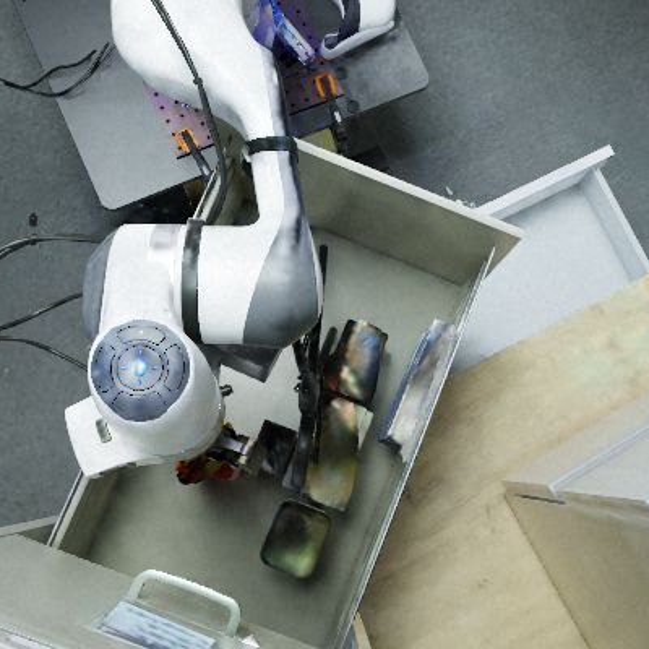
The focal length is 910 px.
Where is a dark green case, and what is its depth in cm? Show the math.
Location: (294, 523)
Edges: (282, 572), (309, 504)
Size in pixels = sqrt((309 - 282)**2 + (572 - 504)**2) = 73 px
Physical size ~ 8.1 cm
Distance = focal length * physical size / size in pixels = 910 * 8.1 / 73 = 101.0 cm
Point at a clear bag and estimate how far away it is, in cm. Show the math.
Location: (427, 352)
Edges: (394, 447), (445, 322)
Size in pixels = sqrt((445 - 394)**2 + (447 - 322)**2) = 135 px
Physical size ~ 15.9 cm
Distance = focal length * physical size / size in pixels = 910 * 15.9 / 135 = 107.2 cm
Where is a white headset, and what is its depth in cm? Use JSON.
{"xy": [364, 12], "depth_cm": 151.5}
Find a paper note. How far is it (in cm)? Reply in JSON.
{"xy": [125, 620], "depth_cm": 65.8}
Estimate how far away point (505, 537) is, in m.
1.342
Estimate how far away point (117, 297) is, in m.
0.674
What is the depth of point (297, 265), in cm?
70.9
